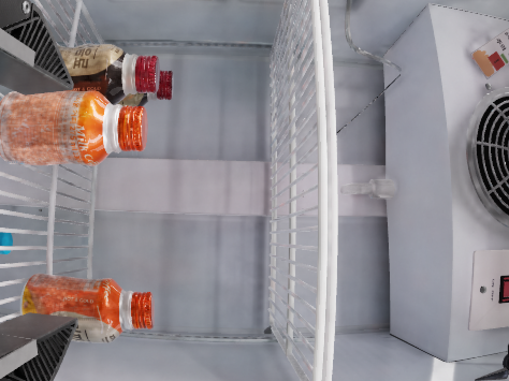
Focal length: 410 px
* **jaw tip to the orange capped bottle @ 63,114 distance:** 14.0 cm
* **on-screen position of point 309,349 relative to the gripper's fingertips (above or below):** below
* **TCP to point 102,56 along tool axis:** 16.3 cm
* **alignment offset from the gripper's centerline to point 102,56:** left by 5.2 cm, then up by 13.7 cm
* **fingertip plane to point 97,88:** 16.9 cm
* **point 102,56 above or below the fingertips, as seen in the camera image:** above
